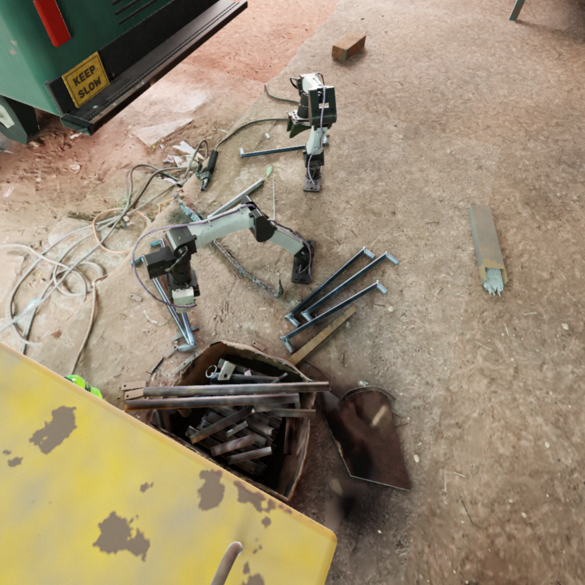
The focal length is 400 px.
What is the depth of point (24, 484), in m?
0.554
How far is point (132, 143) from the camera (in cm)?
227.9
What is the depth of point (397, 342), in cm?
132.3
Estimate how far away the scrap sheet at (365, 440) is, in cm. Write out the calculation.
True size ≈ 17.6 cm
Endpoints: (338, 448), (396, 433)
Apparent size = √((396 − 338)² + (448 − 433)²) = 60 px
Distance from the camera = focal length × true size / apparent size = 400 × 17.6 / 60 = 117.3 cm
